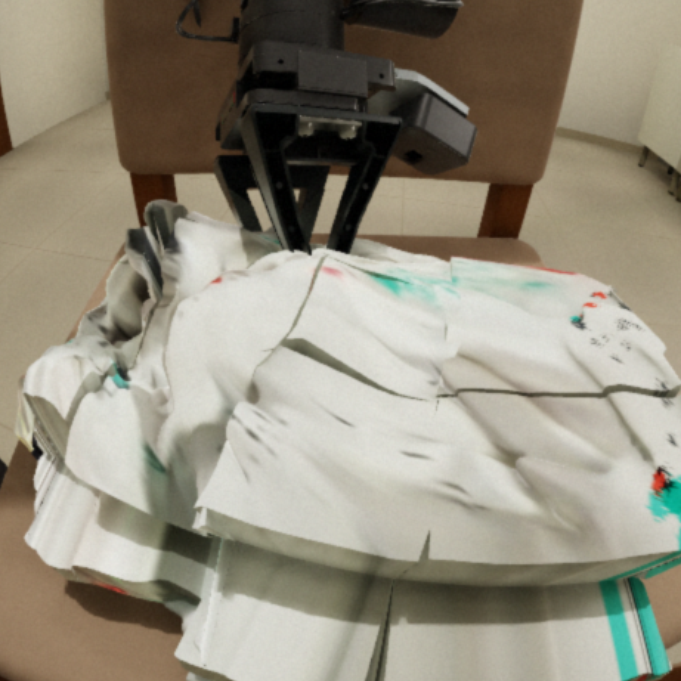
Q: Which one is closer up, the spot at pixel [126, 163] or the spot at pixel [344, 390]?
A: The spot at pixel [344, 390].
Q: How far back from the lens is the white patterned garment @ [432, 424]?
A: Around 136 mm.
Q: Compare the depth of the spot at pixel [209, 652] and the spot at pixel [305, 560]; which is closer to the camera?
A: The spot at pixel [209, 652].
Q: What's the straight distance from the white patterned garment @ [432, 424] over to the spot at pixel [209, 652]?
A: Around 110 mm.
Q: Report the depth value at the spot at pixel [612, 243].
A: Around 1339 mm.
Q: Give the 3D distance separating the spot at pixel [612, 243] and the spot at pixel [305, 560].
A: Around 1640 mm.
